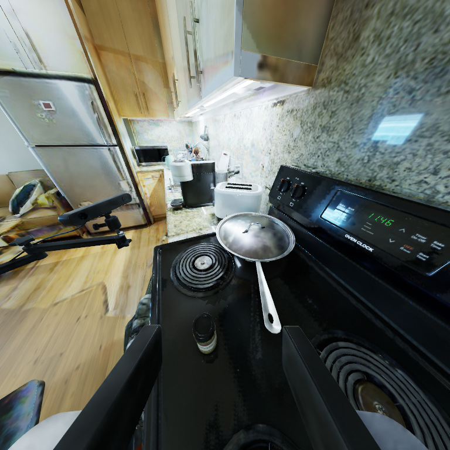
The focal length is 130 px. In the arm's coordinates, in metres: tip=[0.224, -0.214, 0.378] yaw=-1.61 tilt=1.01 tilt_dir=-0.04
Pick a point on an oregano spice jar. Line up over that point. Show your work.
Oregano spice jar: at (211, 345)
Going straight down, the gripper lands at: (223, 393)
Offset right in the picture ≈ -0.025 m
Offset up in the picture ≈ 0.060 m
Picture right, in the arm's axes = (cos(yaw), sin(yaw)) = (cos(-1.61), sin(-1.61)) = (-0.039, -0.999)
Picture up, in the arm's axes = (-sin(yaw), cos(yaw)) = (0.999, -0.039)
Move = offset right × picture right + offset up × picture up = -0.025 × (-0.039, -0.999) + 0.060 × (0.999, -0.039) = (0.061, 0.023) m
Goal = tip + move = (0.224, -0.214) + (0.061, 0.023) = (0.285, -0.191) m
Distance to move = √(0.061² + 0.023²) = 0.065 m
Lined up to begin with (within 0.02 m)? 0.065 ≥ 0.02, so no
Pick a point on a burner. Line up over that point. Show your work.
Burner: at (366, 391)
Going straight down, the gripper lands at: (223, 393)
Offset right in the picture ≈ 0.264 m
Offset up in the picture ≈ 0.001 m
Picture right, in the arm's axes = (cos(yaw), sin(yaw)) = (cos(-1.61), sin(-1.61)) = (-0.039, -0.999)
Picture up, in the arm's axes = (-sin(yaw), cos(yaw)) = (0.999, -0.039)
Move = offset right × picture right + offset up × picture up = 0.264 × (-0.039, -0.999) + 0.001 × (0.999, -0.039) = (-0.009, -0.264) m
Goal = tip + move = (0.224, -0.214) + (-0.009, -0.264) = (0.215, -0.478) m
Distance to move = √((-0.009)² + (-0.264)²) = 0.264 m
Lined up to begin with (within 0.02 m)? 0.264 ≥ 0.02, so no
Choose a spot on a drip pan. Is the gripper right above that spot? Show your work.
Drip pan: at (324, 337)
Going straight down, the gripper lands at: (223, 393)
Offset right in the picture ≈ 0.242 m
Offset up in the picture ≈ 0.084 m
Picture right, in the arm's axes = (cos(yaw), sin(yaw)) = (cos(-1.61), sin(-1.61)) = (-0.039, -0.999)
Picture up, in the arm's axes = (-sin(yaw), cos(yaw)) = (0.999, -0.039)
Move = offset right × picture right + offset up × picture up = 0.242 × (-0.039, -0.999) + 0.084 × (0.999, -0.039) = (0.074, -0.245) m
Goal = tip + move = (0.224, -0.214) + (0.074, -0.245) = (0.298, -0.459) m
Distance to move = √(0.074² + (-0.245)²) = 0.256 m
Lined up (within 0.02 m)? 0.256 ≥ 0.02, so no
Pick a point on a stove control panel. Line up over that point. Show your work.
Stove control panel: at (372, 232)
Going straight down, the gripper lands at: (223, 393)
Offset right in the picture ≈ 0.364 m
Offset up in the picture ≈ 0.234 m
Picture right, in the arm's axes = (cos(yaw), sin(yaw)) = (cos(-1.61), sin(-1.61)) = (-0.039, -0.999)
Picture up, in the arm's axes = (-sin(yaw), cos(yaw)) = (0.999, -0.039)
Move = offset right × picture right + offset up × picture up = 0.364 × (-0.039, -0.999) + 0.234 × (0.999, -0.039) = (0.220, -0.373) m
Goal = tip + move = (0.224, -0.214) + (0.220, -0.373) = (0.444, -0.587) m
Distance to move = √(0.220² + (-0.373)²) = 0.433 m
Lined up to begin with (within 0.02 m)? 0.433 ≥ 0.02, so no
